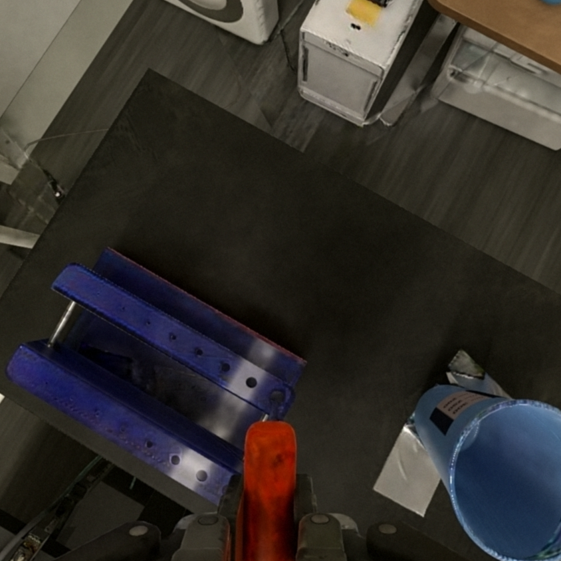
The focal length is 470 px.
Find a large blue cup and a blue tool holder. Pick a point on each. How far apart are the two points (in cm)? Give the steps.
Large blue cup: at (521, 502), depth ≈ 31.5 cm
Blue tool holder: at (171, 355), depth ≈ 33.1 cm
Gap across the image ≈ 25.7 cm
Depth gap = 33.1 - 31.5 = 1.6 cm
Total distance = √(gap across the image² + depth gap²) = √(25.7² + 1.6²) = 25.7 cm
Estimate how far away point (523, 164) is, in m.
1.43
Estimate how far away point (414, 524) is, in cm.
39.3
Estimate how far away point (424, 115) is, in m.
1.45
